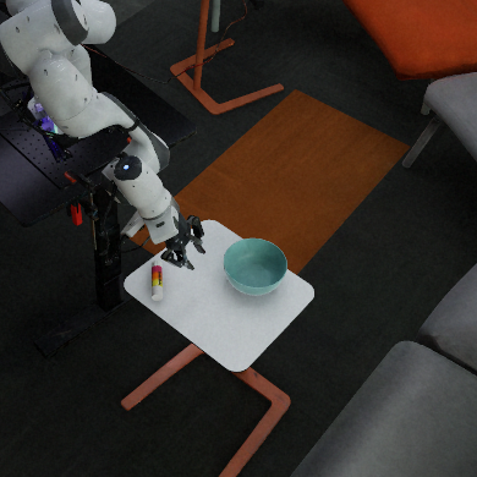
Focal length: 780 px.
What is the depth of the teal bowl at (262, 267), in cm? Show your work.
Physical span ≈ 16.9 cm
Opposite edges: (223, 267), (287, 267)
Span in pixels = 287 − 223 = 64 px
Distance = focal length × physical span ÷ span in pixels = 780 × 16.9 ÷ 64 = 206.0 cm
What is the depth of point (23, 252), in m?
2.949
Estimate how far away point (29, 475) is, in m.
2.390
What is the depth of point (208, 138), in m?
3.407
